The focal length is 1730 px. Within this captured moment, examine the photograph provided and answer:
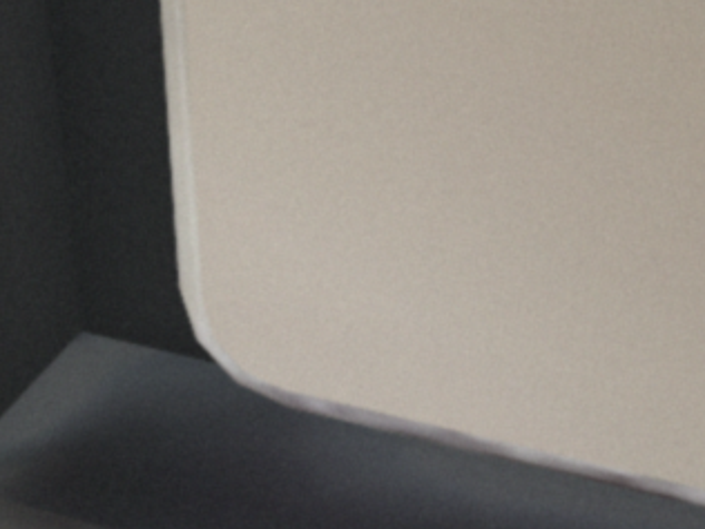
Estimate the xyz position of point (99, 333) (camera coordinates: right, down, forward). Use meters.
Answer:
(-0.021, 0.006, 0.141)

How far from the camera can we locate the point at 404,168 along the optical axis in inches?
4.36

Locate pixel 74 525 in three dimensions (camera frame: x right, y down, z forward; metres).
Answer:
(-0.020, 0.019, 0.122)

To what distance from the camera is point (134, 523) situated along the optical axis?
0.12 m

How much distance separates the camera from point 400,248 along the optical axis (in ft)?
0.37

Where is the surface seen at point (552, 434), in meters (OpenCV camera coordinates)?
(0.014, 0.012, 0.117)

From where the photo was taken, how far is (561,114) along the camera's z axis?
10.5 cm

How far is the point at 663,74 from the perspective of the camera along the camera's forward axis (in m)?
0.10

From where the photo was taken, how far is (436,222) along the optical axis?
0.11 m

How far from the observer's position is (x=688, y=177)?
10.4 cm

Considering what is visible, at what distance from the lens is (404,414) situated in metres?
0.12

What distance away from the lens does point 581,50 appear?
0.10 metres
